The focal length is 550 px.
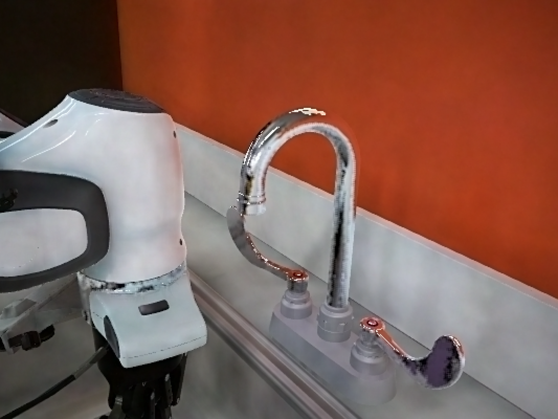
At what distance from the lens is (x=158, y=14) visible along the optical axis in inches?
35.89

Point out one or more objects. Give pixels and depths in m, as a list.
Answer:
- faucet spout (250,164): 0.408 m
- faucet handle (237,224): 0.584 m

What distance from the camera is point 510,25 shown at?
0.43m

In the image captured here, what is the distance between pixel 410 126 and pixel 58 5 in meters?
0.75

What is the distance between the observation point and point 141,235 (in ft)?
1.30

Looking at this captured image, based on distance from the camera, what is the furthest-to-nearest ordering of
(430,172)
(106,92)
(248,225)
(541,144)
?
(248,225) → (430,172) → (541,144) → (106,92)

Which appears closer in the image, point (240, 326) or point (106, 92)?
point (106, 92)

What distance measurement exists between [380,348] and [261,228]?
31.9 centimetres

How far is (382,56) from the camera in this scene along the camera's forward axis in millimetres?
540

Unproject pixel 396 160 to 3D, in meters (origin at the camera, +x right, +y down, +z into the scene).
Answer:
(0.117, -0.049, 0.553)

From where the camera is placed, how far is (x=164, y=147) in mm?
390

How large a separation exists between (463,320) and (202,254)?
1.132 ft

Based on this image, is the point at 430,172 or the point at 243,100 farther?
the point at 243,100

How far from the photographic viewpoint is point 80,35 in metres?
1.02

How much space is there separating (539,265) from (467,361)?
4.71 inches

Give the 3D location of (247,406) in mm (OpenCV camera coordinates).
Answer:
(-31, 193, 540)

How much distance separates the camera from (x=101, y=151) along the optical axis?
36.7 cm

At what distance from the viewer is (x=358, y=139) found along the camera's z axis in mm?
590
